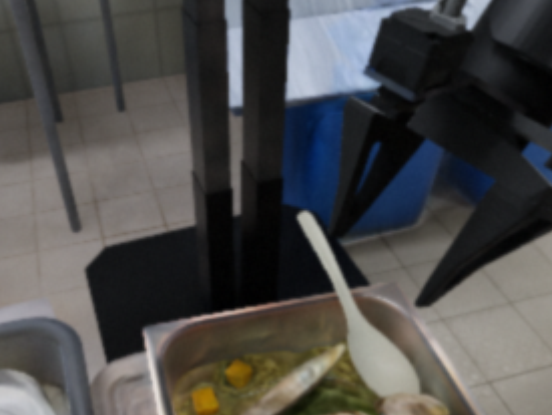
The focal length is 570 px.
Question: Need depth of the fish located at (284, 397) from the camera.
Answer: 45.1 cm.

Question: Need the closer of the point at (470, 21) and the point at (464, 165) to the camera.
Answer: The point at (470, 21).

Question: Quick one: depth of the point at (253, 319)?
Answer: 54.4 cm.

